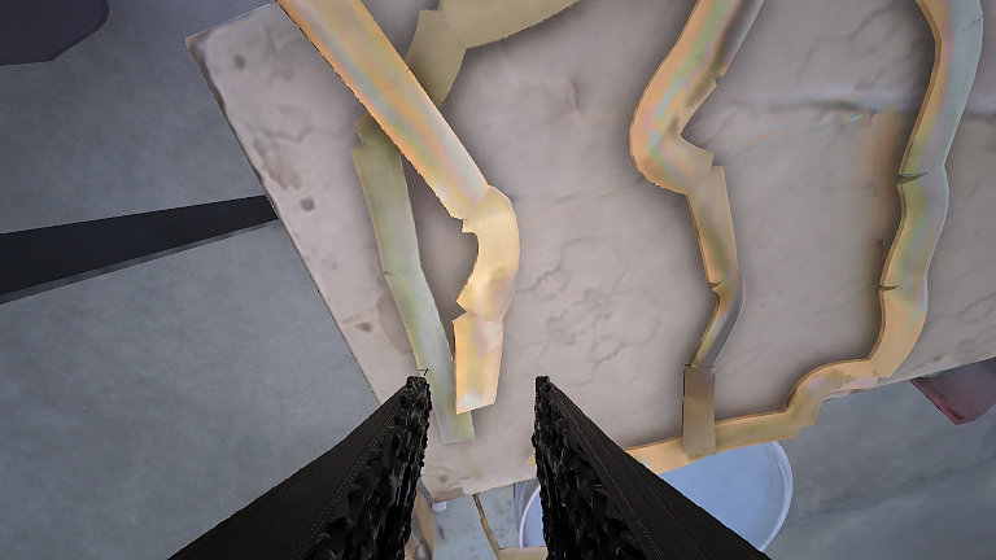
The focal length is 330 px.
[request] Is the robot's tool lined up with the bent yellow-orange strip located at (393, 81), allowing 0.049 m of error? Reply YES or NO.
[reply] NO
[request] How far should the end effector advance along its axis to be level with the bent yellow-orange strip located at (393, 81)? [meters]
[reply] The bent yellow-orange strip located at (393, 81) is 0.060 m ahead.
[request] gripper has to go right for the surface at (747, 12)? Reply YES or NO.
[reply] YES
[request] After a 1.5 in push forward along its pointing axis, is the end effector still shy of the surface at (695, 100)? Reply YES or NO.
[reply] YES
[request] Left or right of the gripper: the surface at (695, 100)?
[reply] Right, that's it.
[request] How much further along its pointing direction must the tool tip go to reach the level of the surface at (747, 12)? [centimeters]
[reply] 6.7 cm in the pointing direction.
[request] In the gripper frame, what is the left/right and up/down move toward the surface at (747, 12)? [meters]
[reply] The alignment correction needed for the surface at (747, 12) in the gripper frame is 0.091 m to the right and 0.105 m up.
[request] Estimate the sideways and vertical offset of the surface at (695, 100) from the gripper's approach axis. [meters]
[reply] Aligning the claw with the surface at (695, 100) in the tool frame takes 0.079 m to the right and 0.078 m up.
